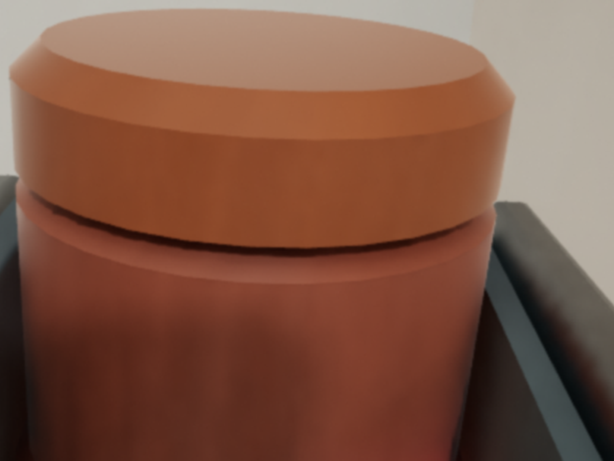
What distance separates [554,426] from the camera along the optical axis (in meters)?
0.048

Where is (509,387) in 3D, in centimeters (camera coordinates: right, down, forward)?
(1.2, 1.0, 5.5)

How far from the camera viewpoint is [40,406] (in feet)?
0.192

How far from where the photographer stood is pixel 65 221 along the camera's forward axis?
52 millimetres

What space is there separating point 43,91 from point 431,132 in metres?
0.022

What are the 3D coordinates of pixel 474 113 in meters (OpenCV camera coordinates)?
(0.009, -0.007, 0.051)

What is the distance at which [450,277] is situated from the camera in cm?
5.4

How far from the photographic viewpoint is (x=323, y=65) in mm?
53

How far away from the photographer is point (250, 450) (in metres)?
0.052

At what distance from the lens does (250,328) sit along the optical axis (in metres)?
0.049

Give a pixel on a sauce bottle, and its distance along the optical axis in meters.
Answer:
(199,351), 0.049 meters

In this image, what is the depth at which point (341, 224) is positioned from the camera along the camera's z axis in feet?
0.156
